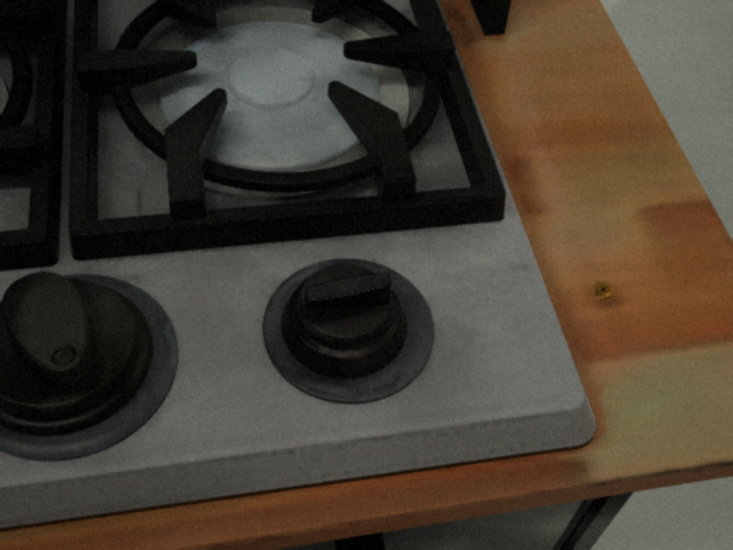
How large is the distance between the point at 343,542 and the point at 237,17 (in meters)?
0.20

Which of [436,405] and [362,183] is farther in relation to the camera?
[362,183]

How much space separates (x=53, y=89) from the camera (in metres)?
0.30

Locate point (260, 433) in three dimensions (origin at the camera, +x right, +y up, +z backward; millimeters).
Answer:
(-29, -43, -238)

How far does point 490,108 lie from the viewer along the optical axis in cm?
34.5

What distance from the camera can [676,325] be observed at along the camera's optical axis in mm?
288

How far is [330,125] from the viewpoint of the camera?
0.30 metres

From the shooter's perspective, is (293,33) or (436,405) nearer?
(436,405)

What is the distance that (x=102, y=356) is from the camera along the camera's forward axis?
9.20 inches

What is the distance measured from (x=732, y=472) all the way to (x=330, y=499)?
0.12 metres

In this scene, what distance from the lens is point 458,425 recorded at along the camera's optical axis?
24.4 centimetres

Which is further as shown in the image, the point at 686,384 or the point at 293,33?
the point at 293,33

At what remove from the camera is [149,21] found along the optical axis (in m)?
0.32

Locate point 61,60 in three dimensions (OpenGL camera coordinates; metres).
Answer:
(-0.109, 0.077, -0.316)

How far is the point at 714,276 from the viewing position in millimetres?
302

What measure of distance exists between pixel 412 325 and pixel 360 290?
26 mm
